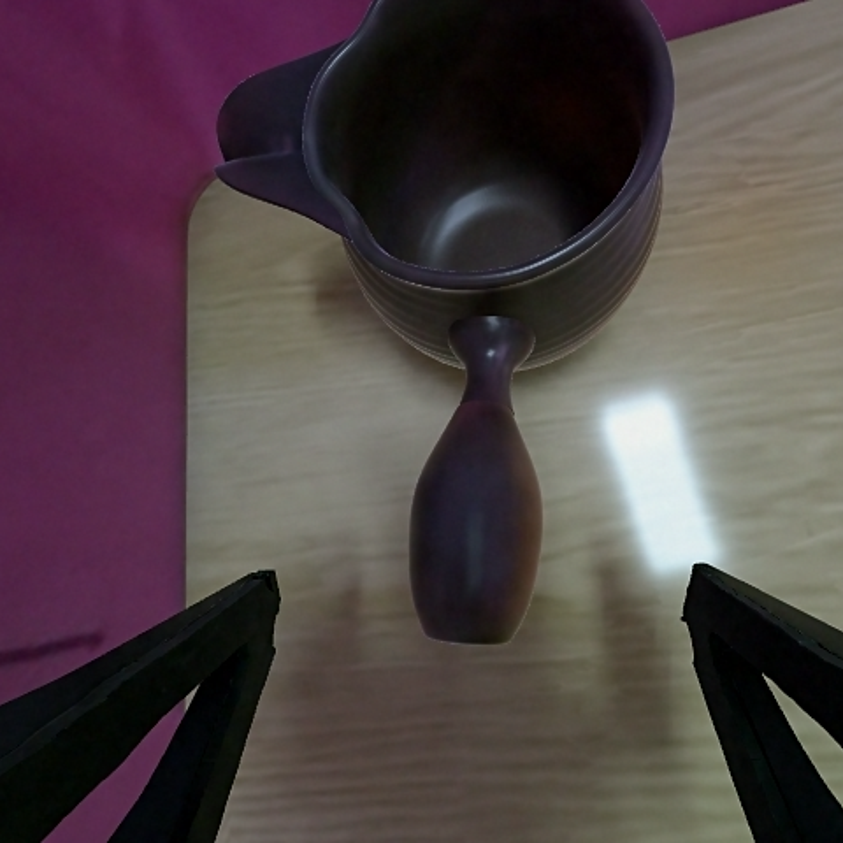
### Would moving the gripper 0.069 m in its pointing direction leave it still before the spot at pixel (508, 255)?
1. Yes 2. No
1

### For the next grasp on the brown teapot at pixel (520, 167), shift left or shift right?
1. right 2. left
1

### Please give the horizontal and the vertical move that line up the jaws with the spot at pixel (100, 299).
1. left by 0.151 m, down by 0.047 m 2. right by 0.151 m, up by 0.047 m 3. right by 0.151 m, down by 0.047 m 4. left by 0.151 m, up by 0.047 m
4

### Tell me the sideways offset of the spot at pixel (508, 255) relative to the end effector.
Right by 0.013 m.

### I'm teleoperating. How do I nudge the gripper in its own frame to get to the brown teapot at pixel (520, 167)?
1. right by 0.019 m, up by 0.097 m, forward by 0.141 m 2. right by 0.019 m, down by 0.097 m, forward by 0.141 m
1

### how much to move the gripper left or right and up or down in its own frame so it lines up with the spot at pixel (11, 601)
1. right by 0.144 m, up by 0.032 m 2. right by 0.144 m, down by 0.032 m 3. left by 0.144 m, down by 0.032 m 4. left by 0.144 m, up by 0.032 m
3

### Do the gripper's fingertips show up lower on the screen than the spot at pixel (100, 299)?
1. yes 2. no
1

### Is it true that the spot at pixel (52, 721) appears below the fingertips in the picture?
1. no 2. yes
2

